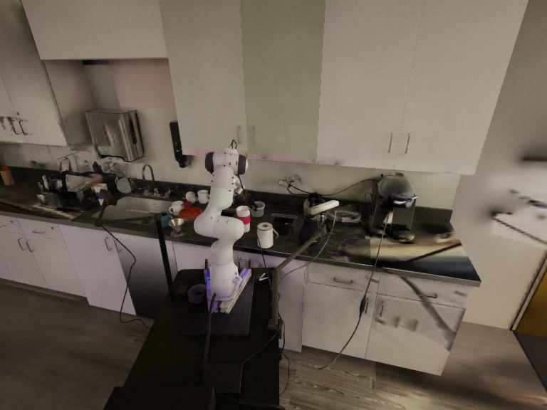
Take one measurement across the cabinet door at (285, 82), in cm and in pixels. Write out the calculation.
Real span ≈ 43.0 cm
Edge pixels: (243, 82), (321, 82)
Span in pixels = 321 - 243 = 78 px
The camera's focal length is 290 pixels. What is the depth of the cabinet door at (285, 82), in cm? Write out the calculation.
Depth = focal length · real span / span in pixels = 290 · 43.0 / 78 = 159.9 cm
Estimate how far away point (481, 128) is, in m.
1.413
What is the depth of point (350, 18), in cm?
136.3
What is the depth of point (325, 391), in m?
1.810
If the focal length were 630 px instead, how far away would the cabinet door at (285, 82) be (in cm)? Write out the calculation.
Depth = focal length · real span / span in pixels = 630 · 43.0 / 78 = 347.3 cm
